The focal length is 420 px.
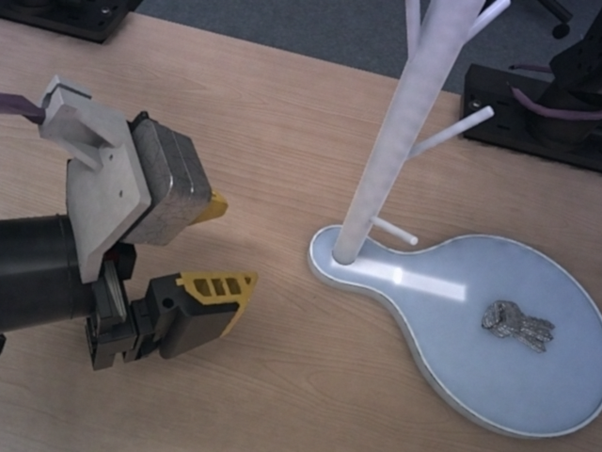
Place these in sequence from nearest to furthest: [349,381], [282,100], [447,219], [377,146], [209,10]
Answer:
[377,146], [349,381], [447,219], [282,100], [209,10]

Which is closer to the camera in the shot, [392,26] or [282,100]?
[282,100]

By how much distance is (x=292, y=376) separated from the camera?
32.6 cm

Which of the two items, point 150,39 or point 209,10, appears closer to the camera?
point 150,39

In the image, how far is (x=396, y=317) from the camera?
358 mm

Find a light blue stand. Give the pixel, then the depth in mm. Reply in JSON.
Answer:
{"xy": [452, 279], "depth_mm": 377}

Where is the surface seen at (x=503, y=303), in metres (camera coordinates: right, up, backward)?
(0.166, -0.064, -0.358)

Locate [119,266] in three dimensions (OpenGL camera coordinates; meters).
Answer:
(-0.091, -0.020, -0.208)

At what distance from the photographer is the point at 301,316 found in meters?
0.35

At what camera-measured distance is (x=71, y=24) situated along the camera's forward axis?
0.48 m

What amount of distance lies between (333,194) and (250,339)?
0.17 meters

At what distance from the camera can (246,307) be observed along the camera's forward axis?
35.0 centimetres

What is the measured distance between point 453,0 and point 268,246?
252 mm

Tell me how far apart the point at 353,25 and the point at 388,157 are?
1.58 m

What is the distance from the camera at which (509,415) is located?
12.67 inches

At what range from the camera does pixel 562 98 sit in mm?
433

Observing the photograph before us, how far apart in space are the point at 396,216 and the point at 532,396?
18.4 centimetres

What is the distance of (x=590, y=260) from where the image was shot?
1.382 ft
